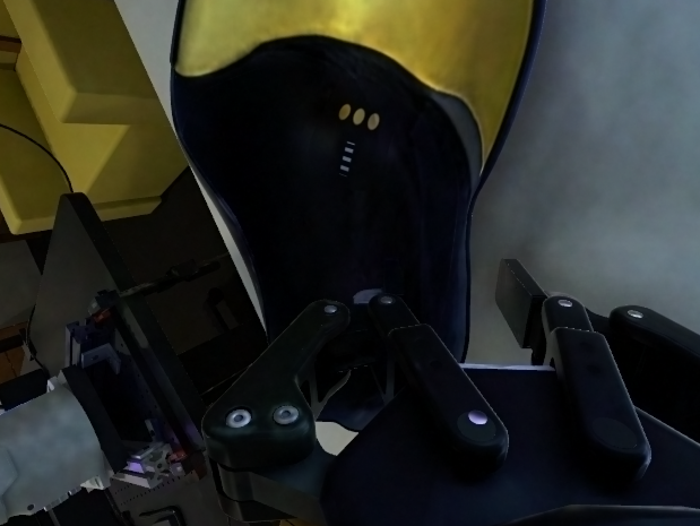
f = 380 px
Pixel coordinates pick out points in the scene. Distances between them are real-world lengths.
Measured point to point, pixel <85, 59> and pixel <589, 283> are 1139 millimeters apart.
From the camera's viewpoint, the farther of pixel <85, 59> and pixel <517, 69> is pixel <85, 59>.
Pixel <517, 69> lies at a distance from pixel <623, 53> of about 47 millimeters.
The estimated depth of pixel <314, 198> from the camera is 231 millimeters.
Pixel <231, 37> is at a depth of 185 millimeters.
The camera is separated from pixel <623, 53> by 134 millimeters.
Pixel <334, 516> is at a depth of 66 millimeters.
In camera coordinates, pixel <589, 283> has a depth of 159 millimeters.
